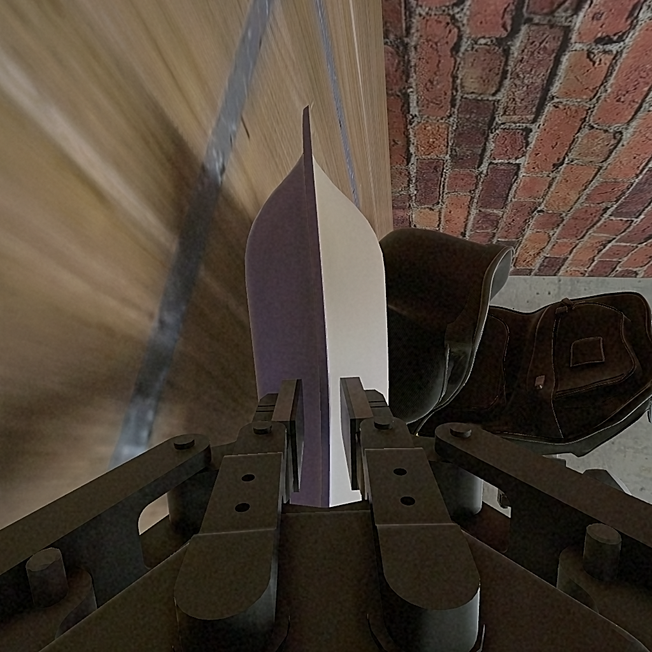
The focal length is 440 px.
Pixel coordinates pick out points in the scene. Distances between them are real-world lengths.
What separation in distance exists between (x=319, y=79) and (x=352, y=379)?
285mm

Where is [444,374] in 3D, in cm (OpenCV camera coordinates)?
(11.2, 4.5, 41.7)

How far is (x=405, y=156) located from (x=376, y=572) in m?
0.903

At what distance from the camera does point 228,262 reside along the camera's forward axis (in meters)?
0.222

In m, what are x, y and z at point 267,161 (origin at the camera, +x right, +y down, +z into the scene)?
(-0.034, -0.096, 0.259)

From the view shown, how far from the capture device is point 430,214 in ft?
3.571

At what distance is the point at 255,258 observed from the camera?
172 mm

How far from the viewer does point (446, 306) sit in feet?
1.508

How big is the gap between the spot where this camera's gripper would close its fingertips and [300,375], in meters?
0.024

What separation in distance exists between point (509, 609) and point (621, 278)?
5.402 feet

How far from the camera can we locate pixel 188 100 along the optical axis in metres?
0.173

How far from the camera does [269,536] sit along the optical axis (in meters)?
0.064

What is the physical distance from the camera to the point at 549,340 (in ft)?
1.918

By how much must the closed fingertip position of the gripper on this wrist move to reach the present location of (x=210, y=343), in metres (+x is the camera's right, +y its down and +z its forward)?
(-0.054, -0.021, 0.060)

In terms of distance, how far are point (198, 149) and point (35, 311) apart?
0.330 feet

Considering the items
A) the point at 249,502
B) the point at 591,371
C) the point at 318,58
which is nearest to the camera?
the point at 249,502

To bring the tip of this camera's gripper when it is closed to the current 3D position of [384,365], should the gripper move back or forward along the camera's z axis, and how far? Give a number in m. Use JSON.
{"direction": "forward", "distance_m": 0.049}

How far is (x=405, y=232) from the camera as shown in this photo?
0.581 meters

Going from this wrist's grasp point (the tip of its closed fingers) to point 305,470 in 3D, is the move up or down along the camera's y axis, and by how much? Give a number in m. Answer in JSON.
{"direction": "down", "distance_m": 0.029}

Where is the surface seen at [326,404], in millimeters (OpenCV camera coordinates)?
(0, 26, 148)

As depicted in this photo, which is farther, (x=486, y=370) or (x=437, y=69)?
(x=437, y=69)

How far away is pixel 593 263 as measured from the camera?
121.6 centimetres

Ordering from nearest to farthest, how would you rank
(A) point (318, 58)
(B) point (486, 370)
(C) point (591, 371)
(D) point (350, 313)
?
(D) point (350, 313), (A) point (318, 58), (C) point (591, 371), (B) point (486, 370)

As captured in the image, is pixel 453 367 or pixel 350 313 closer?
pixel 350 313

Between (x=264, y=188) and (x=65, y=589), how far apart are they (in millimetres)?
223

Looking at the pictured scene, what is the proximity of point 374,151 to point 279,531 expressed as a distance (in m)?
0.670
